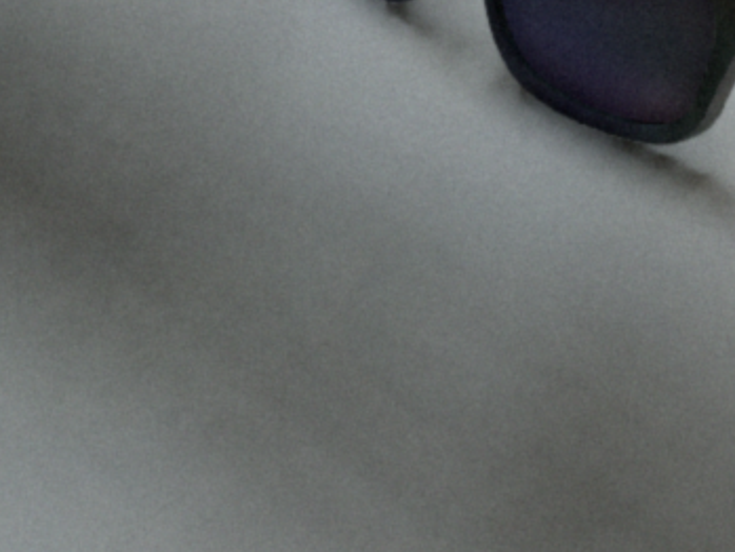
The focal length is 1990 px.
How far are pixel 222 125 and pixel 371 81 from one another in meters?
0.037

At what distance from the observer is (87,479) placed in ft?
0.995

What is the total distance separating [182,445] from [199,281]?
4.6 cm

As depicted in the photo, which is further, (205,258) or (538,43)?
(538,43)

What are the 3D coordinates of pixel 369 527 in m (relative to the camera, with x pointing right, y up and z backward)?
(0.000, -0.038, -0.298)

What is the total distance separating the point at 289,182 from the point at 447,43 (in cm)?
6.9

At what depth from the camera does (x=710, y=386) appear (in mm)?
332

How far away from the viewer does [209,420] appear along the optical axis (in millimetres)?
317

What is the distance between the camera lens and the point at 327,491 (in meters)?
0.304

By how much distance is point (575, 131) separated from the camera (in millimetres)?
401

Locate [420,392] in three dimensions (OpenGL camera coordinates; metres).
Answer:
(0.009, -0.019, -0.326)

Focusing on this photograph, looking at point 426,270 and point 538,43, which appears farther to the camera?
point 538,43

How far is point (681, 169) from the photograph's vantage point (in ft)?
1.281

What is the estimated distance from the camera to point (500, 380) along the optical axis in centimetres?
33.0

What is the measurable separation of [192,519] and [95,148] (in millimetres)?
110

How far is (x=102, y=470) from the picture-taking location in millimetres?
305
